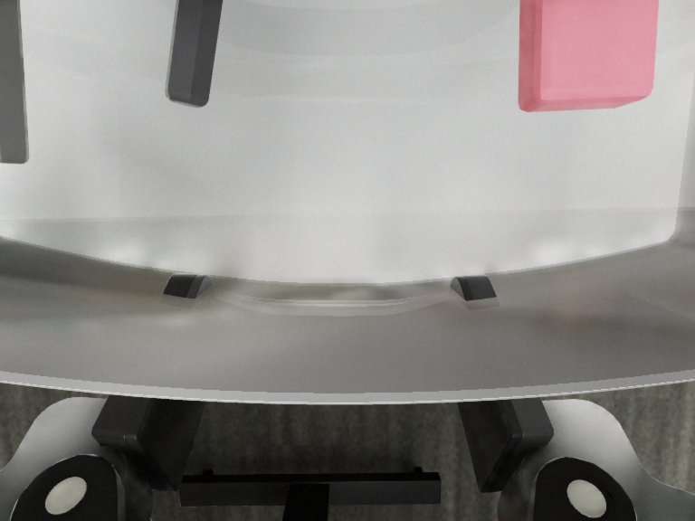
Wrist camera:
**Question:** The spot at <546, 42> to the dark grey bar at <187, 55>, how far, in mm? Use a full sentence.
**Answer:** Going straight from the spot at <546, 42> to the dark grey bar at <187, 55> covers 67 millimeters.

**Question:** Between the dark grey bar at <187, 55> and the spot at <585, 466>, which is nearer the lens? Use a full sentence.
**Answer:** Checking the spot at <585, 466> against the dark grey bar at <187, 55>, the one with less depth is the spot at <585, 466>.

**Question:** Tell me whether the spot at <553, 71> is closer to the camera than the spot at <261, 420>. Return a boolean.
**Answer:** True

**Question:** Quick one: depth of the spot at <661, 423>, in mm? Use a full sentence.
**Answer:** Measured from the camera, the spot at <661, 423> is 1030 millimeters away.

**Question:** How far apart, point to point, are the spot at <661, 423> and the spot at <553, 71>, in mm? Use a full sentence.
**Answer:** The 3D distance between the spot at <661, 423> and the spot at <553, 71> comes to 1257 millimeters.

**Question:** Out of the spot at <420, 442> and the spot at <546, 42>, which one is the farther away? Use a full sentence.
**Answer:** From the camera's viewpoint, the farther of the spot at <420, 442> and the spot at <546, 42> is the spot at <420, 442>.

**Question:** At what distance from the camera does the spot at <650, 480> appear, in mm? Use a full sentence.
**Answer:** The camera is separated from the spot at <650, 480> by 61 millimeters.

